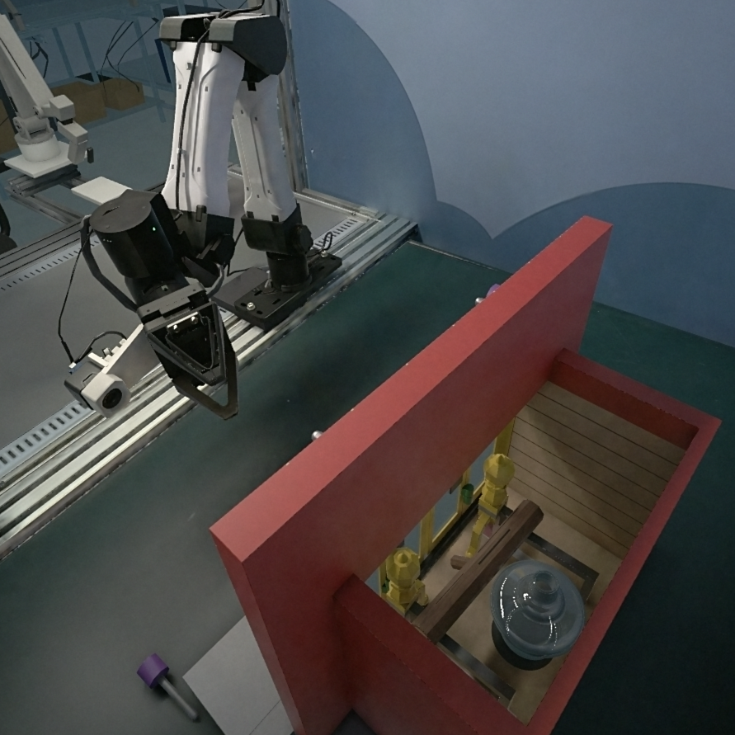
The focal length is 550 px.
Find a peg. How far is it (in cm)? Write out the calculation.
Location: (148, 669)
Opposite edges: (143, 661), (197, 715)
Apparent size = sqrt((197 - 143)^2 + (715 - 661)^2) = 76 px
Real size ≈ 6.6 cm
Distance from the camera = focal length * real size / apparent size = 550 * 6.6 / 76 = 47.8 cm
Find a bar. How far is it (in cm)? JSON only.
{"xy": [550, 548], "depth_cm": 49.8}
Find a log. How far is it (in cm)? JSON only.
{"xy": [490, 564], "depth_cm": 46.7}
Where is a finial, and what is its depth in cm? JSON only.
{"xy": [498, 473], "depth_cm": 47.4}
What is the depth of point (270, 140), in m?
0.729
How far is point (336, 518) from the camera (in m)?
0.282
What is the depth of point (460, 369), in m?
0.324
